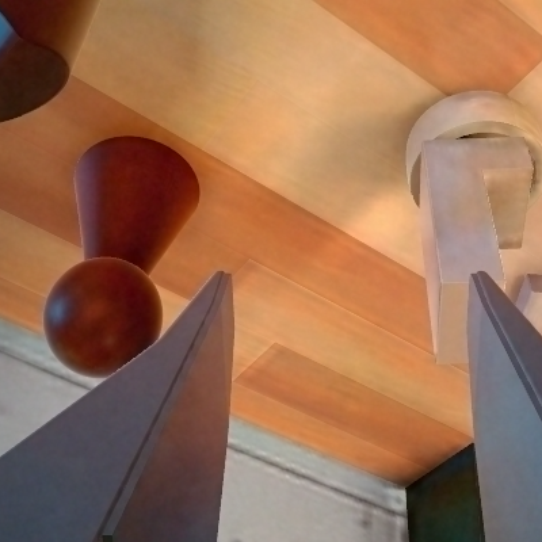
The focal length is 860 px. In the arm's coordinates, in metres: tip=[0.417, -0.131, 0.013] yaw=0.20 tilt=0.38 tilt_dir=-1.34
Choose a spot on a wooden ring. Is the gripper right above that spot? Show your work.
Wooden ring: at (515, 123)
Going straight down, the gripper lands at: (343, 9)
Error right in the image ≈ 0.048 m
Error up in the image ≈ -0.026 m
Image right, in the arm's axes = (cos(yaw), sin(yaw)) = (cos(0.20), sin(0.20)) = (0.980, 0.199)
Image up, in the arm's axes = (-sin(yaw), cos(yaw)) = (-0.199, 0.980)
Move = error right * image right + error up * image up = 0.048 * (0.980, 0.199) + (-0.026) * (-0.199, 0.980) = (0.052, -0.016) m
New position = tip + move = (0.417, -0.131) + (0.052, -0.016) = (0.469, -0.147) m
Distance to move = sqrt(0.052^2 + (-0.016)^2) = 0.054 m
Lined up (within 0.02 m)? 0.054 >= 0.02, so no
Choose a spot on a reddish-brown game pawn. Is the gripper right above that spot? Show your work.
Reddish-brown game pawn: at (157, 186)
Going straight down, the gripper lands at: (343, 9)
Error right in the image ≈ -0.054 m
Error up in the image ≈ -0.047 m
Image right, in the arm's axes = (cos(yaw), sin(yaw)) = (cos(0.20), sin(0.20)) = (0.980, 0.199)
Image up, in the arm's axes = (-sin(yaw), cos(yaw)) = (-0.199, 0.980)
Move = error right * image right + error up * image up = -0.054 * (0.980, 0.199) + (-0.047) * (-0.199, 0.980) = (-0.044, -0.057) m
New position = tip + move = (0.417, -0.131) + (-0.044, -0.057) = (0.373, -0.188) m
Distance to move = sqrt((-0.044)^2 + (-0.057)^2) = 0.072 m
Lined up (within 0.02 m)? 0.072 >= 0.02, so no
